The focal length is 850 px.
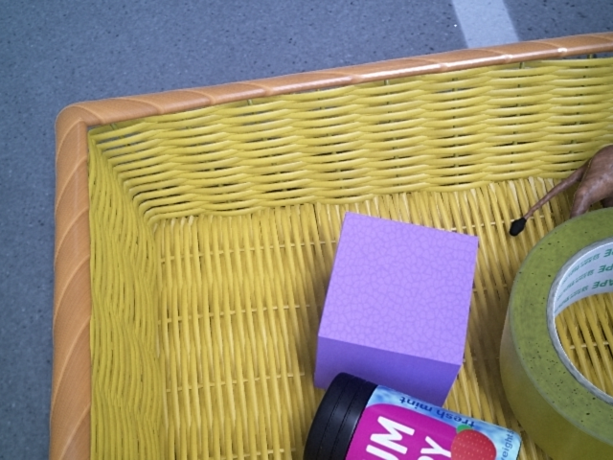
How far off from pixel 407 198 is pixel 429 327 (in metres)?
0.108

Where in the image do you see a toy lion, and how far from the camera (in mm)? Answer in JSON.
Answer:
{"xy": [601, 181], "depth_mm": 385}

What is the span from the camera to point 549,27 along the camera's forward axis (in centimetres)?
48.3

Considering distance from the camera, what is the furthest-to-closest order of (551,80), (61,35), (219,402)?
1. (61,35)
2. (551,80)
3. (219,402)

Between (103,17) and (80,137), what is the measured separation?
0.585 ft

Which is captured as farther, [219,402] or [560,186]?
[560,186]

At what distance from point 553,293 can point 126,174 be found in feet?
0.659

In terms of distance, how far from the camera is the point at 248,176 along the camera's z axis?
411 millimetres

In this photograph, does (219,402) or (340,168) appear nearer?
(219,402)

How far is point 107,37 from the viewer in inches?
20.36

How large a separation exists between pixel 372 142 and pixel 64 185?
5.62 inches

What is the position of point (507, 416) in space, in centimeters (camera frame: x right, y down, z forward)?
(8.7, 8.1, 36.7)

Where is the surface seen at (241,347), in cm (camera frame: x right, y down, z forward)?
(-2.9, 5.3, 38.3)

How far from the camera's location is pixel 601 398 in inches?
12.39

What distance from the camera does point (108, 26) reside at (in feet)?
1.714

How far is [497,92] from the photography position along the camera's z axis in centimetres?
39.7

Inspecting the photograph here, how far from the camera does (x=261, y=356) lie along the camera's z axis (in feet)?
1.242

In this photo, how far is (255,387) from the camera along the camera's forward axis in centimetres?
37.2
